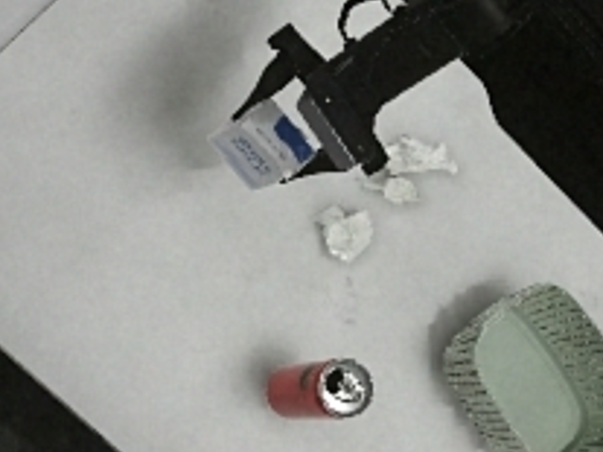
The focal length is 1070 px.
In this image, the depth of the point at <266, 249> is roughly 44.8 inches.
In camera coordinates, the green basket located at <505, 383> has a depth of 47.8 inches.
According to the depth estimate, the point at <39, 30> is 42.8 inches from the camera.
